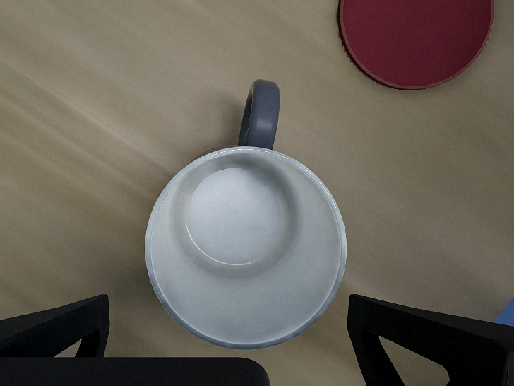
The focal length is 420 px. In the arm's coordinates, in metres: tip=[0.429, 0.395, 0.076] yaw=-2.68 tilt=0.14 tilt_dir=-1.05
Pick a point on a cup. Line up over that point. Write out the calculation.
Cup: pixel (278, 267)
Spot straight below the gripper: (221, 247)
Error right in the picture ≈ 0.033 m
Error up in the picture ≈ -0.008 m
Picture right, in the arm's axes = (cos(yaw), sin(yaw)) = (cos(-2.68), sin(-2.68)) = (-0.895, -0.445)
Picture up, in the arm's axes = (-sin(yaw), cos(yaw)) = (0.445, -0.895)
Move = error right × picture right + error up × picture up = 0.033 × (-0.895, -0.445) + (-0.008) × (0.445, -0.895) = (-0.033, -0.008) m
New position = tip + move = (0.429, 0.395) + (-0.033, -0.008) = (0.396, 0.387) m
Length of the move = √((-0.033)² + (-0.008)²) = 0.034 m
Lined up to begin with (within 0.02 m)? 0.034 ≥ 0.02, so no
